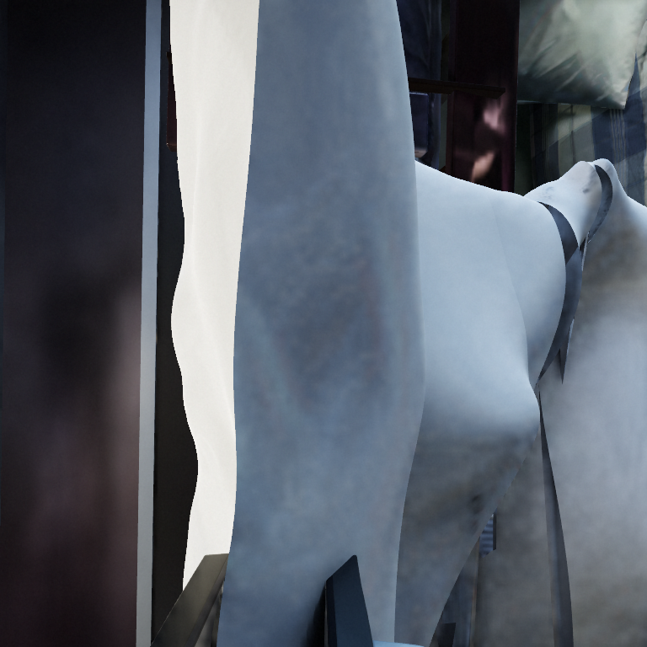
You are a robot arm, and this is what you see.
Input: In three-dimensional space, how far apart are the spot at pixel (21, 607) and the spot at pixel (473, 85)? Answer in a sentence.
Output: Measured in 3D, the distance from the spot at pixel (21, 607) to the spot at pixel (473, 85) is 1.97m.
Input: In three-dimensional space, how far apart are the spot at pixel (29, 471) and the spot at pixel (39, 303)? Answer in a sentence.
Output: Measured in 3D, the distance from the spot at pixel (29, 471) to the spot at pixel (39, 303) is 0.56m.
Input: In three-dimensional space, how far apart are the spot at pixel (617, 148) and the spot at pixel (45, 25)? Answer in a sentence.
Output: Measured in 3D, the distance from the spot at pixel (617, 148) to the spot at pixel (45, 25) is 1.84m.
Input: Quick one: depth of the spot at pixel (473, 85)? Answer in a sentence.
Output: The camera is separated from the spot at pixel (473, 85) by 0.50m.
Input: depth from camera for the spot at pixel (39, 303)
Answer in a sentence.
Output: The spot at pixel (39, 303) has a depth from the camera of 1.50m.
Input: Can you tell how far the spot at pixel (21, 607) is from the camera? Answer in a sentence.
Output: Seen from the camera, the spot at pixel (21, 607) lies at a depth of 1.50m.
